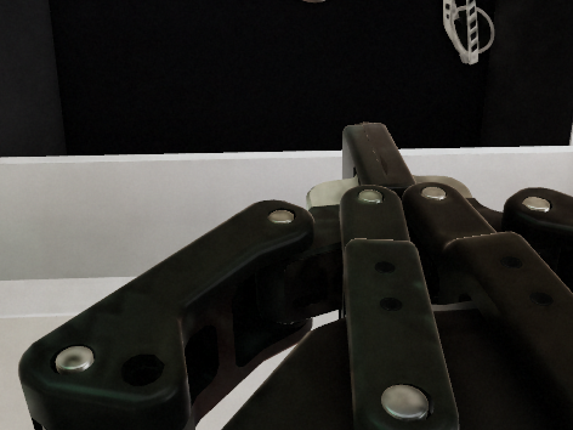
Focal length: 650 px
Report the point-to-point distance between the white sunglasses near (463, 34) and pixel (349, 0). (Unit: centimeters) Roughly is fine. 12 cm.
Checking: how far is pixel (170, 394) from my camera right now, in centimeters? Roughly is fine. 9 cm.
Is pixel (47, 215) nearer the camera than the white sunglasses near (463, 34) is? Answer yes or no. Yes.
How far from pixel (170, 394) is pixel (47, 215), in centimeters? Roughly is fine. 43 cm.
